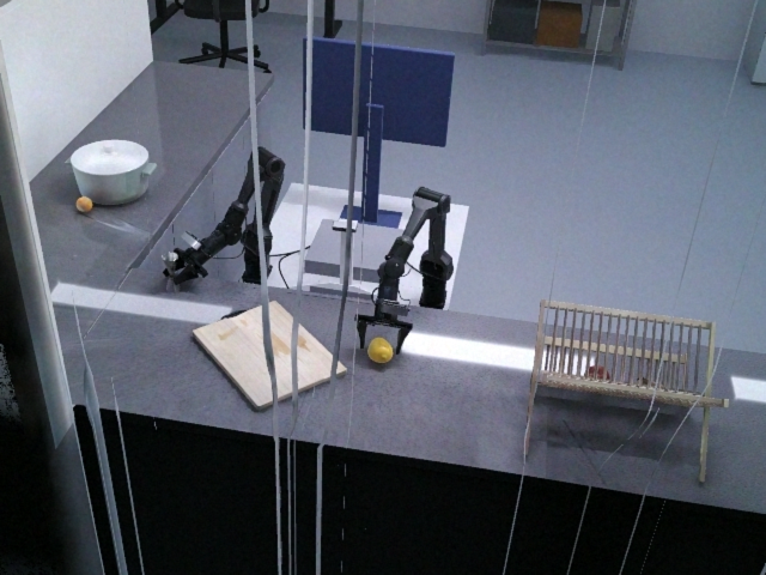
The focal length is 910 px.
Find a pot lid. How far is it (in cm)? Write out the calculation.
Location: (120, 151)
Opposite edges: (71, 157), (148, 157)
Span in pixels = 148 − 71 = 77 px
Physical span ≈ 25.5 cm
Distance = focal length × physical span / span in pixels = 910 × 25.5 / 77 = 301.4 cm
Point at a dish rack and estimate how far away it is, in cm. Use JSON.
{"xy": [552, 376], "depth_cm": 211.6}
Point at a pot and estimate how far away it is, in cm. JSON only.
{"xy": [109, 183], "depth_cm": 307.9}
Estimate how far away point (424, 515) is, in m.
2.376
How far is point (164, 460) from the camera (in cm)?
242.0
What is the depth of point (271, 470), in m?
2.373
